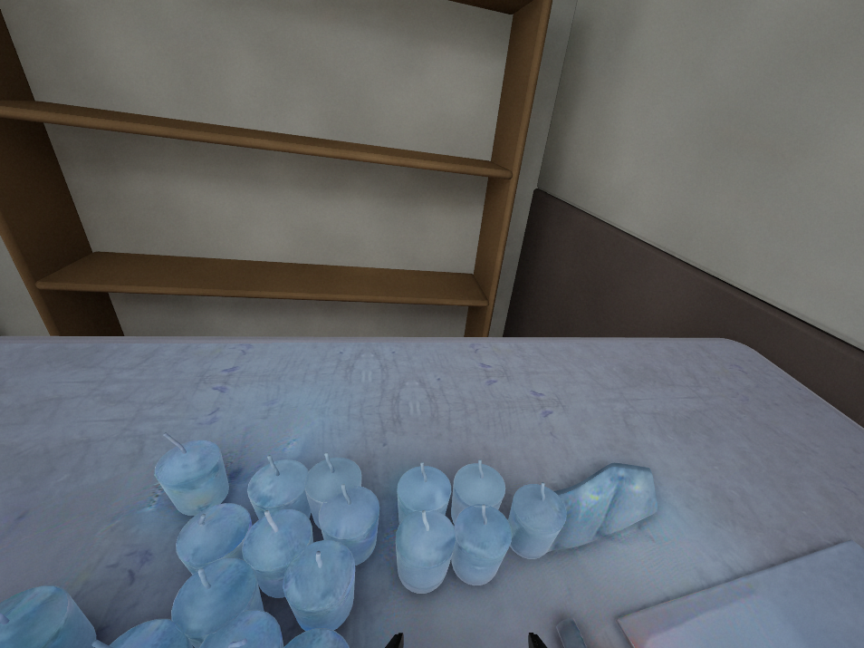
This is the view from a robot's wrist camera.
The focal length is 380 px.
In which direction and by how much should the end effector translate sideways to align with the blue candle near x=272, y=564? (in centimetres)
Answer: About 10.9 centimetres to the left, I think.
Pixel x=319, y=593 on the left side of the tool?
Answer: Yes.
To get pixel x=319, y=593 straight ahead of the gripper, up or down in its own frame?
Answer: You'd move down.
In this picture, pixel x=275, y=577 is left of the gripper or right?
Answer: Hmm, left.
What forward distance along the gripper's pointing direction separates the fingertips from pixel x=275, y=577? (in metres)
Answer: It's 0.071 metres.
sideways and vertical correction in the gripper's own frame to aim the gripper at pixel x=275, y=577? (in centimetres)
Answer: The gripper should go 10.8 centimetres to the left and 1.6 centimetres down.
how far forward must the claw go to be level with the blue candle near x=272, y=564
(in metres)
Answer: I'd say 0.068 metres.
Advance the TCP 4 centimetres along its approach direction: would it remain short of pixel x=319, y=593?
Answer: Yes.
